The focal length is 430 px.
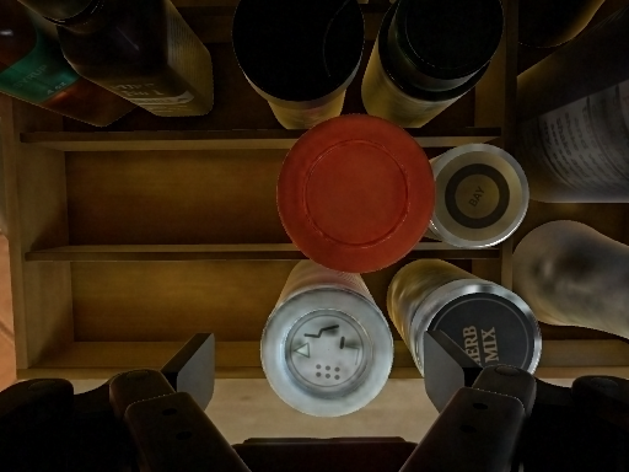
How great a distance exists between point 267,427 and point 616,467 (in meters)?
0.23

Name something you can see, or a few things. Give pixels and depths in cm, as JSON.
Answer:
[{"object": "dark bottle", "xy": [168, 53], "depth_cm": 18.6}]

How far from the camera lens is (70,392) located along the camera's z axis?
0.10 m

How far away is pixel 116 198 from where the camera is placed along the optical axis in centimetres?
26.8

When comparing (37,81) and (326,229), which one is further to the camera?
(37,81)

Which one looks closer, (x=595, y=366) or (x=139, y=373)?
(x=139, y=373)

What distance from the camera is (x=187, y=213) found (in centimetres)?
26.8

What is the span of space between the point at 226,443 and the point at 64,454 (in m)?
0.05

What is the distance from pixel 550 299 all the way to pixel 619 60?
0.13 metres

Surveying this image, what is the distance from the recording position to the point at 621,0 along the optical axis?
10.01 inches

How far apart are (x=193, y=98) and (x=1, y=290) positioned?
4.245 feet

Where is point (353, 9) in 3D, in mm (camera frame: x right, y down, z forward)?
(14, -83, 157)

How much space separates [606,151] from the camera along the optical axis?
0.16m

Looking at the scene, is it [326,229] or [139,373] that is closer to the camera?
[139,373]

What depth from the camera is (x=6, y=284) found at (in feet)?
3.96

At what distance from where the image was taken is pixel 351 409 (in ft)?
0.52

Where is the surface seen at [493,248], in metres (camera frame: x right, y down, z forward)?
(0.095, 0.007, 0.228)

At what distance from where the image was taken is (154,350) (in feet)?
0.84
